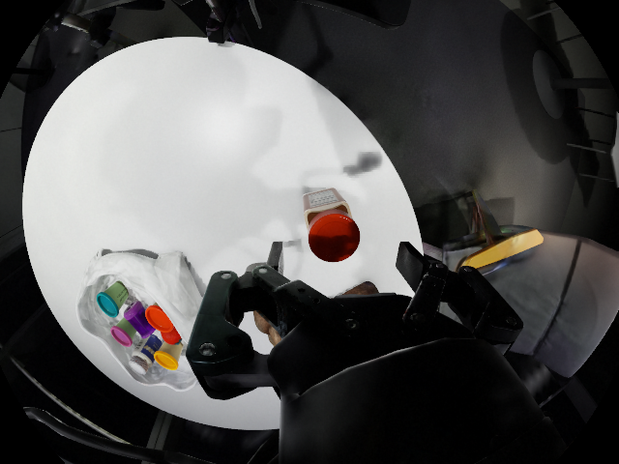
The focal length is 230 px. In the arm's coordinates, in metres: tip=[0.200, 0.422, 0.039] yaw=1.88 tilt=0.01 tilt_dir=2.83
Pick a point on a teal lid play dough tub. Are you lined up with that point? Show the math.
Teal lid play dough tub: pixel (120, 296)
Going straight down, the gripper lands at: (337, 237)
Gap right in the image ≈ -0.343 m
Gap up in the image ≈ -0.146 m
Image right, in the arm's axes = (cos(yaw), sin(yaw)) = (cos(1.88), sin(1.88)) = (-0.304, 0.953)
Image up, in the arm's axes = (-sin(yaw), cos(yaw)) = (-0.953, -0.304)
Move = gap right * image right + gap up * image up = -0.343 * (-0.304, 0.953) + (-0.146) * (-0.953, -0.304) = (0.243, -0.282) m
Goal = tip + move = (0.200, 0.422) + (0.243, -0.282) = (0.443, 0.140) m
Length of the move = sqrt(0.243^2 + (-0.282)^2) = 0.372 m
Lined up (within 0.02 m)? 0.372 >= 0.02, so no
